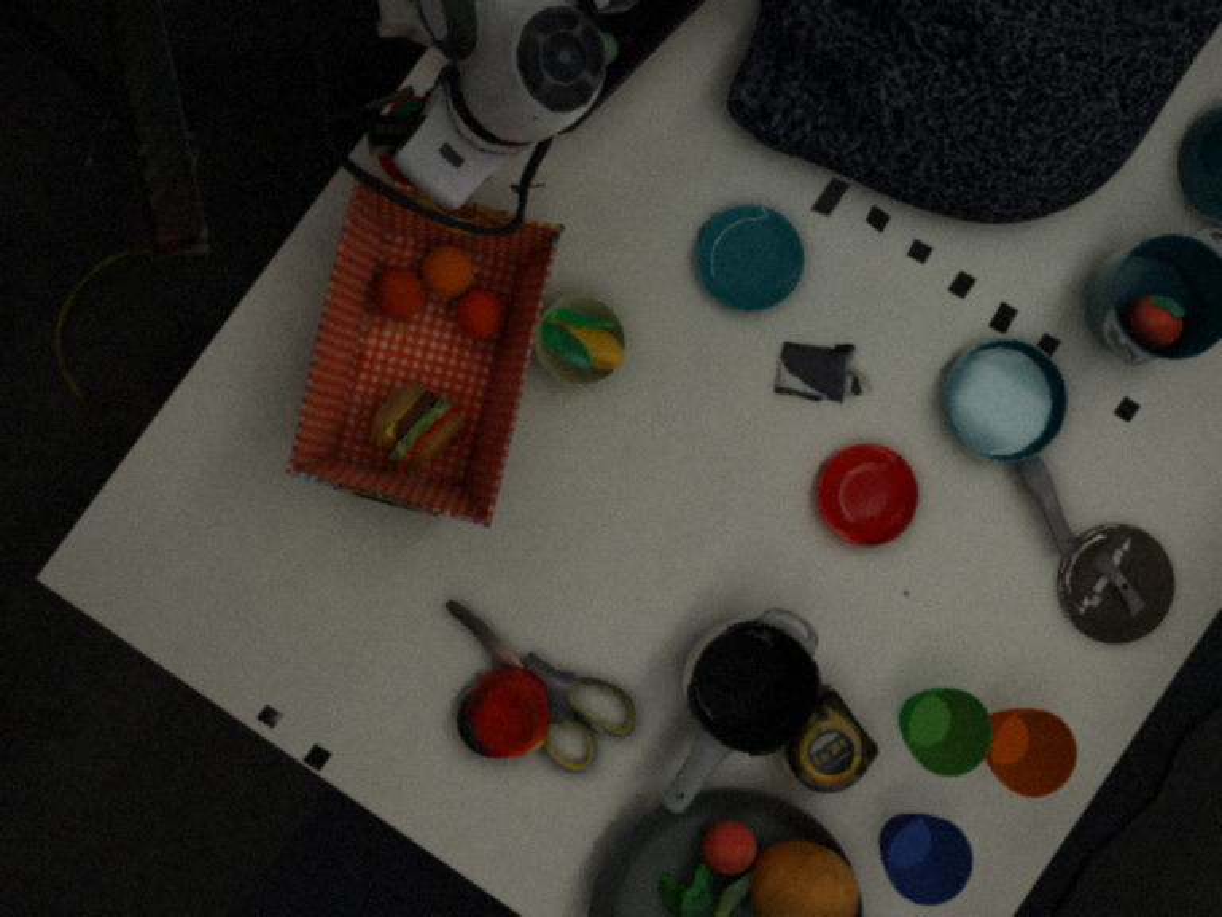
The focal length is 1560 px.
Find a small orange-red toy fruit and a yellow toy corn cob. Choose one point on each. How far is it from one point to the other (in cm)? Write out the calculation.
Small orange-red toy fruit: at (489, 308), depth ≈ 138.4 cm
Yellow toy corn cob: at (575, 336), depth ≈ 138.8 cm
Difference in the image plane ≈ 8.0 cm
Depth difference = 138.8 - 138.4 = 0.4 cm
Straight-line distance = √(difference in the image plane² + depth difference²) = √(8.0² + 0.4²) = 8.0 cm
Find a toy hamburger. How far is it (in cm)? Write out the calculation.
Pixel: (420, 433)
Edge pixels: (386, 452), (441, 398)
Size in the image = √((441 - 386)² + (452 - 398)²) = 77 px
True size ≈ 6.8 cm
Depth = focal length · true size / size in the image = 1560 · 6.8 / 77 = 137.8 cm
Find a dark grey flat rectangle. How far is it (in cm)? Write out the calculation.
Pixel: (826, 365)
Edge pixels: (776, 372), (865, 374)
Size in the image = √((865 - 776)² + (374 - 372)²) = 89 px
True size ≈ 8.3 cm
Depth = focal length · true size / size in the image = 1560 · 8.3 / 89 = 145.5 cm
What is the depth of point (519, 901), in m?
1.425
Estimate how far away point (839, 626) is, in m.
1.452
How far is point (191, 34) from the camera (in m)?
2.184
